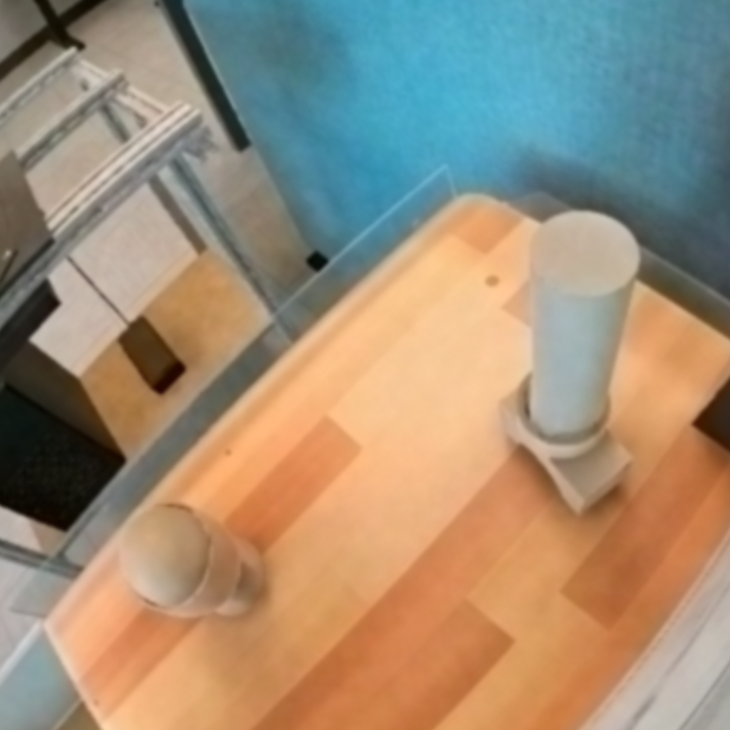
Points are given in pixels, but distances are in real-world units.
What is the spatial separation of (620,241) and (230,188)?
4.254 feet

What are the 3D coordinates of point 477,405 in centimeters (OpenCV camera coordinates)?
(5.7, 2.0, 27.7)

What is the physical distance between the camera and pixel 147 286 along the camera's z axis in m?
1.213

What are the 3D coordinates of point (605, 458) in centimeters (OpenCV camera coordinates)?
(10.0, 4.0, 21.8)

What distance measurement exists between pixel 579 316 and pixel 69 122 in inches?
21.94

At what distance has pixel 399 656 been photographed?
230mm

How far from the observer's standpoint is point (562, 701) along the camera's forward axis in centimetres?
19.9

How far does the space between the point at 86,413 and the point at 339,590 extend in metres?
0.661

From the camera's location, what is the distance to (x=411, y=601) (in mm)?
240

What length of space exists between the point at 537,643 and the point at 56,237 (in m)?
0.396

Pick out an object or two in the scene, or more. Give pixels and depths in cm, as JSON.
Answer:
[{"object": "hollow ring", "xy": [588, 441], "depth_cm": 21.0}, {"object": "beige ball", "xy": [175, 543], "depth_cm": 20.6}, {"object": "footed cup", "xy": [245, 582], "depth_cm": 25.6}, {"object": "tall cylinder", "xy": [601, 286], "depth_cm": 12.5}]

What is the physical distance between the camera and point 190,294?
0.906 meters

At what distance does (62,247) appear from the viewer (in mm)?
375

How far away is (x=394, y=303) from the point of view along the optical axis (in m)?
0.322

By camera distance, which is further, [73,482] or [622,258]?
[73,482]

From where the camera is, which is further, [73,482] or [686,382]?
[73,482]

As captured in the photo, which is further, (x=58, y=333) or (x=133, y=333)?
(x=58, y=333)

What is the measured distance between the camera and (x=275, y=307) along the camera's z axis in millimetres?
789
